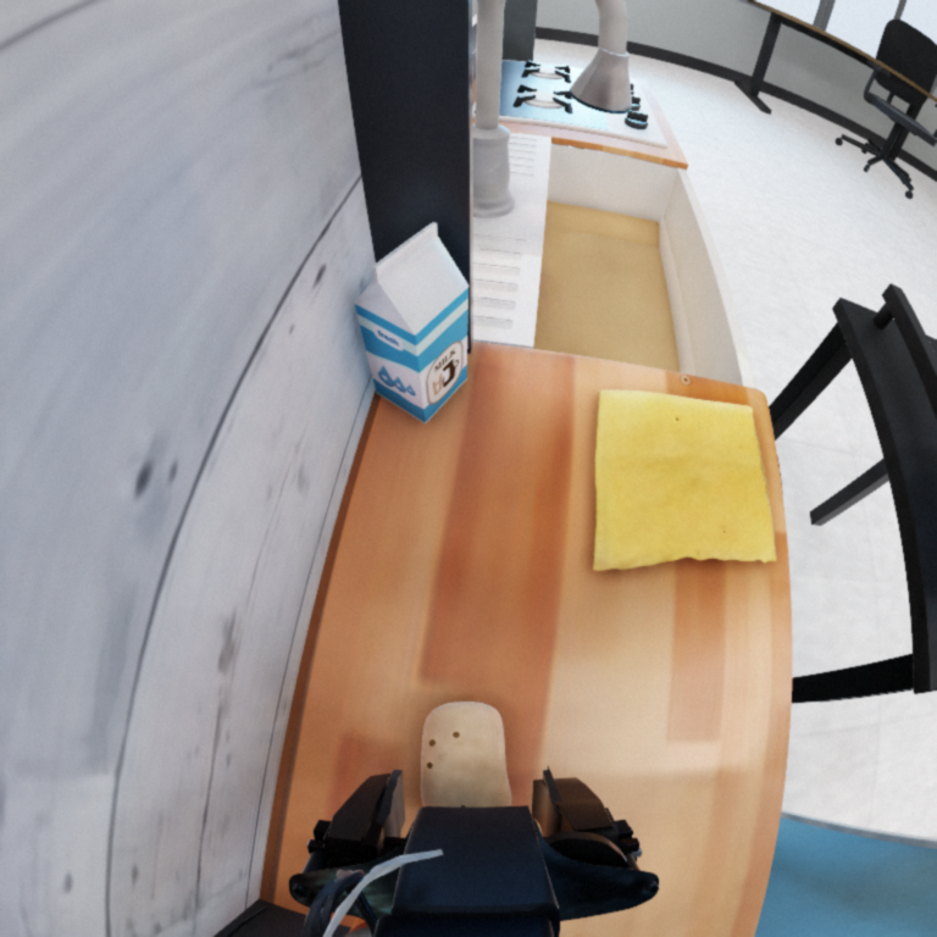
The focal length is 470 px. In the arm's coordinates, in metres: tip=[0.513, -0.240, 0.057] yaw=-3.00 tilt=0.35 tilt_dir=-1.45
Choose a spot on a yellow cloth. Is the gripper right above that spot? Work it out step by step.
Yellow cloth: at (665, 500)
Where the gripper would land: (472, 797)
Gap right in the picture ≈ 0.103 m
Gap up in the picture ≈ 0.136 m
Picture right, in the arm's axes = (cos(yaw), sin(yaw)) = (cos(-3.00), sin(-3.00)) = (-0.990, -0.141)
Picture up, in the arm's axes = (-sin(yaw), cos(yaw)) = (0.141, -0.990)
Move = gap right · picture right + gap up · picture up = 0.103 · (-0.990, -0.141) + 0.136 · (0.141, -0.990) = (-0.083, -0.149) m
Goal = tip + move = (0.513, -0.240) + (-0.083, -0.149) = (0.430, -0.389) m
Length of the move = √((-0.083)² + (-0.149)²) = 0.171 m
Lined up (within 0.02 m)? 0.171 ≥ 0.02, so no
